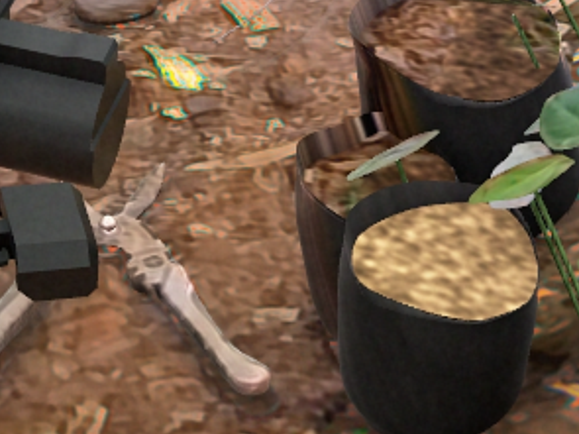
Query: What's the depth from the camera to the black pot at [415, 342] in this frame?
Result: approximately 1.22m
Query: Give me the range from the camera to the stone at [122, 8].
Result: approximately 1.54m
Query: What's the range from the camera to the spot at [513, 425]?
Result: approximately 1.26m
